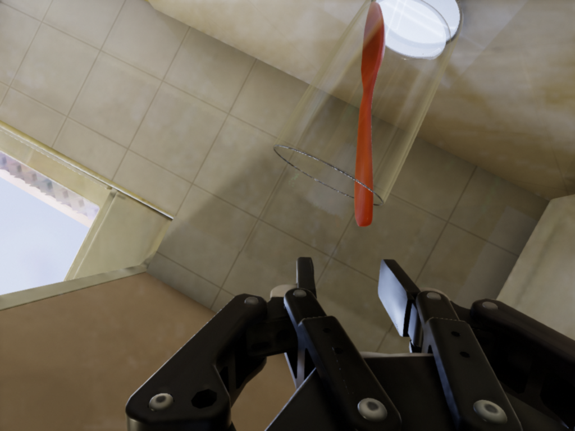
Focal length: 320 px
lens-to-clear drinking glass at (362, 82) distance (meters): 0.182
the spot at pixel (466, 184) camera range (meters): 0.401
distance from camera to the spot at pixel (300, 361) (meters): 0.102
